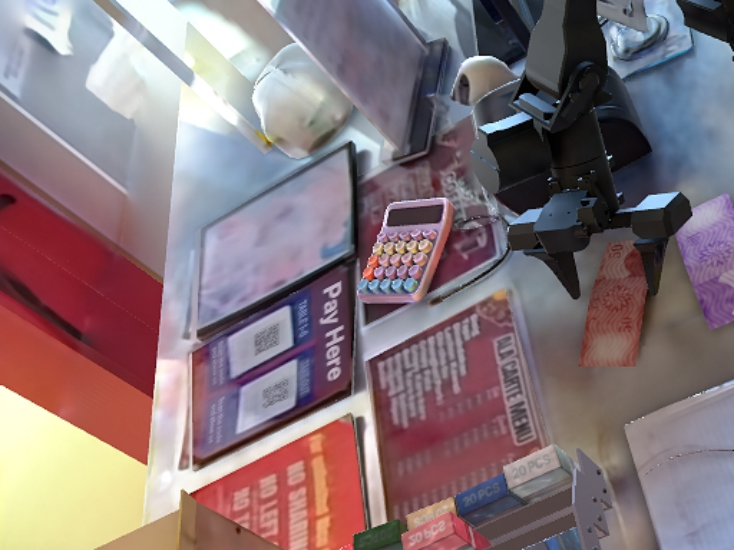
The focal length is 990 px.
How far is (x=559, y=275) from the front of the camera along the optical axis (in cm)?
106.8

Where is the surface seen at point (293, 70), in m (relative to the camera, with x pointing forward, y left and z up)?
(1.568, 0.117, 0.324)

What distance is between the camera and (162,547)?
0.923m

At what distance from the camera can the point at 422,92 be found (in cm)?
147.5

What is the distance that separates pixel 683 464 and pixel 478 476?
227 millimetres

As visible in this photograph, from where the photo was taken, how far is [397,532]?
3.102 ft

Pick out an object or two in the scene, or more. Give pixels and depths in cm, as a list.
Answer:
- black framed pastel panel (248, 268): 150.1 cm
- red banknote (611, 301): 105.8 cm
- pink calculator (392, 262): 128.3 cm
- upright sign holder (360, 50): 137.9 cm
- plum payment sign (303, 370): 130.8 cm

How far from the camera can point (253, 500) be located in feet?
4.041

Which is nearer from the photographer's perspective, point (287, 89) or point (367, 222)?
point (367, 222)

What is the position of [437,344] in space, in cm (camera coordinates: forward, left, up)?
(119.0, -8.5, -8.4)

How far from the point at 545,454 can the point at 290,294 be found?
1.977 feet

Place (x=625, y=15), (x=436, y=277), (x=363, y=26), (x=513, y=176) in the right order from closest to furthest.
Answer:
(x=513, y=176) → (x=625, y=15) → (x=436, y=277) → (x=363, y=26)

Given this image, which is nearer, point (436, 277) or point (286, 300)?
point (436, 277)

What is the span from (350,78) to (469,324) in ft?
1.296

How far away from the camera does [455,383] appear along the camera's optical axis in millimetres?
1140

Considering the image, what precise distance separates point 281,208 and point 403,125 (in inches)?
9.51

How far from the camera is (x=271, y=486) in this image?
1.225 m

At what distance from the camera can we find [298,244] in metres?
1.456
